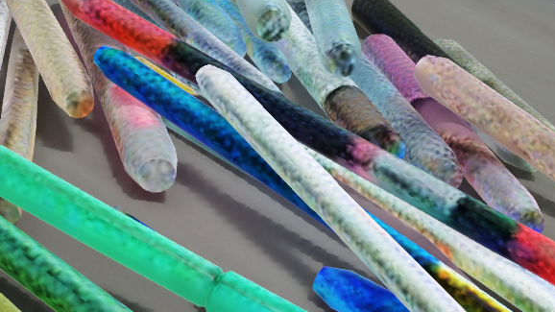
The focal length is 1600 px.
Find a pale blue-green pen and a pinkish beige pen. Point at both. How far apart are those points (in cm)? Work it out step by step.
Pale blue-green pen: at (319, 4), depth ~ 44.7 cm
Pinkish beige pen: at (430, 74), depth ~ 42.0 cm
Gap across the image ~ 3.5 cm
Depth gap = 44.7 - 42.0 = 2.7 cm
Straight-line distance = sqrt(gap across the image**2 + depth gap**2) = sqrt(3.5**2 + 2.7**2) = 4.4 cm
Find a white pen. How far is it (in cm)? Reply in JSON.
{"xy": [267, 134], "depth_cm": 32.8}
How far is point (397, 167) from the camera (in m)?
0.351
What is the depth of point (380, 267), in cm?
30.0
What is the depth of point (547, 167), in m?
0.402
